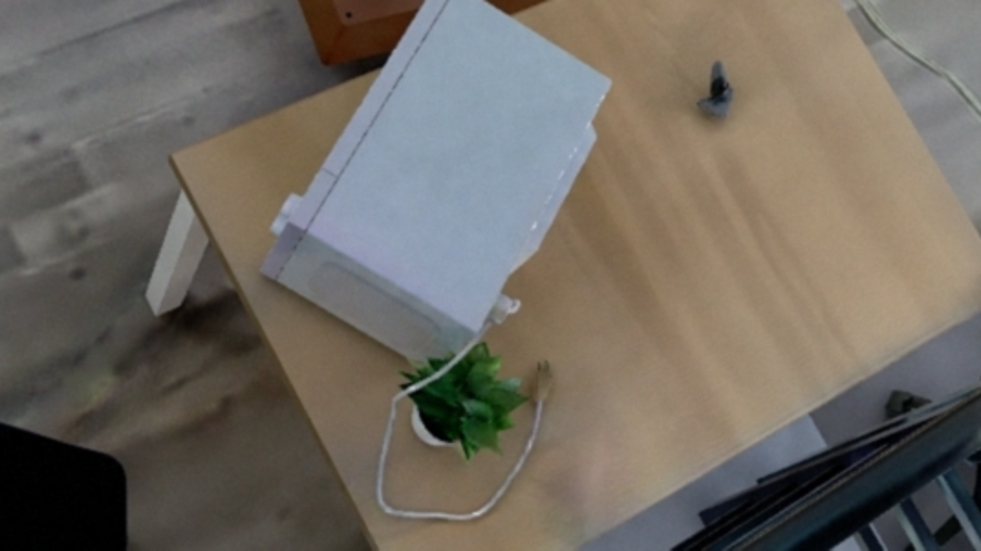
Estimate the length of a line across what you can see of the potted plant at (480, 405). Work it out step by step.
True span: about 15.8 cm
Opposite edges: (429, 442), (518, 379)
Span in pixels = sqrt((518 - 429)^2 + (442 - 379)^2) = 109 px
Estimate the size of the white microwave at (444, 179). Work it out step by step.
True span: about 51.4 cm
Opposite edges: (353, 325), (537, 33)
Span in pixels = sqrt((537 - 353)^2 + (325 - 33)^2) = 345 px
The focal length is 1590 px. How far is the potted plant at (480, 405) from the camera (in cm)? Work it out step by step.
Depth = focal length * true span / span in pixels = 1590 * 15.8 / 109 = 230.5 cm
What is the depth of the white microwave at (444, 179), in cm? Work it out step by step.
Depth = focal length * true span / span in pixels = 1590 * 51.4 / 345 = 236.9 cm
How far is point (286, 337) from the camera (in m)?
2.383
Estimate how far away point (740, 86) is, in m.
2.808
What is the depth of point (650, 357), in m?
2.569
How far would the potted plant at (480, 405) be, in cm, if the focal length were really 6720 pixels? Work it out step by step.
Depth = focal length * true span / span in pixels = 6720 * 15.8 / 109 = 974.1 cm
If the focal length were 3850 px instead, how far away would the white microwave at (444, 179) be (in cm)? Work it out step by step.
Depth = focal length * true span / span in pixels = 3850 * 51.4 / 345 = 573.6 cm
